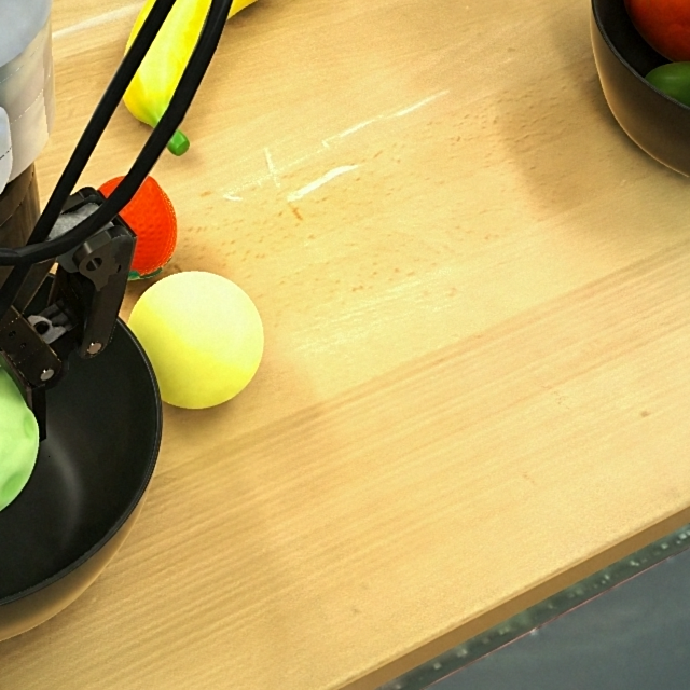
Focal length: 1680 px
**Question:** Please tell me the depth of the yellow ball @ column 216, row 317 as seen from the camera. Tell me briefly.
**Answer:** About 697 millimetres from the camera.

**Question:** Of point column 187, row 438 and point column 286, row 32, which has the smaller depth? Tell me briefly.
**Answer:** Point column 187, row 438 is closest.

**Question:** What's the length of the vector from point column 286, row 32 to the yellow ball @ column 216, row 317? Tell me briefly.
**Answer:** I get 250 millimetres.

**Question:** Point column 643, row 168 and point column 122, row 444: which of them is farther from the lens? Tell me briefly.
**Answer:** Point column 643, row 168 is the farther one.

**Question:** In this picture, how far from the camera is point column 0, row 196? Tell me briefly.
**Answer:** Estimated at 494 millimetres.

